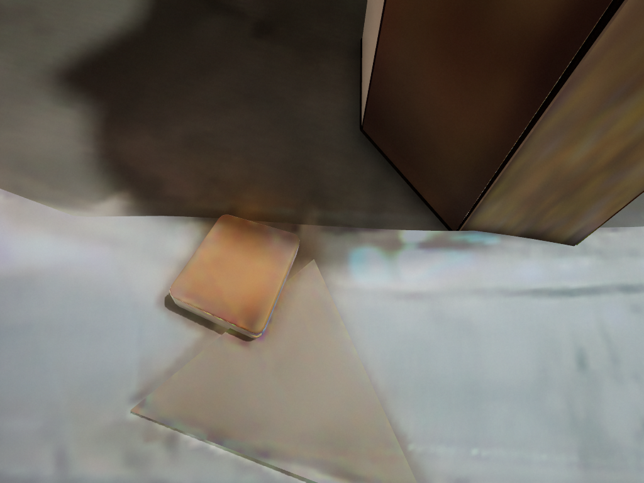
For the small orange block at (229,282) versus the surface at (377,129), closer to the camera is the small orange block at (229,282).
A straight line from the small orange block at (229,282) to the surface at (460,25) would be 10.3 cm long.
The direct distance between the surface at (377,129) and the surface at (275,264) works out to 8.0 cm.
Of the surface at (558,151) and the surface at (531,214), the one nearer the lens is the surface at (558,151).
